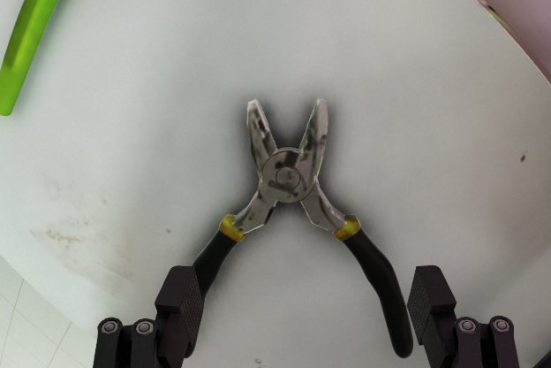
For alignment with the spot at pixel <194, 264>, what lateral step should the arm take, in cm? A rough figure will do. Use signs: + is left. Answer: +5
How far ahead along the tool axis is the black handled pliers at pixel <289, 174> from the TCP, in cm? A rough figure will do. Answer: 6
In the direction the fingers point, how far is the spot at pixel <194, 264> ahead of the jaws, in cm? A rough figure will do. Answer: 5
